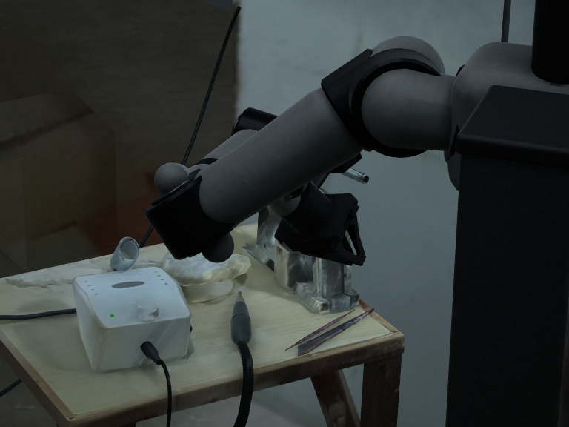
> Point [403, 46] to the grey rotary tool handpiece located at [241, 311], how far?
The vector from point [403, 46] to the grey rotary tool handpiece located at [241, 311] has a length of 2.5 ft.
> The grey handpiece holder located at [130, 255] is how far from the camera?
From the viewpoint of this photo, the grey handpiece holder located at [130, 255] is 8.6 ft away.
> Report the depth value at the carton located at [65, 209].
Measured from the camera, the carton located at [65, 209] is 13.6 ft away.
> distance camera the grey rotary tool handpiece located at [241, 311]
The depth of the grey rotary tool handpiece located at [241, 311] is 8.7 ft.
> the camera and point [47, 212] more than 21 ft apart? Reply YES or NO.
NO
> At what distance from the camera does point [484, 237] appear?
Measured from the camera, point [484, 237] is 5.7 ft away.
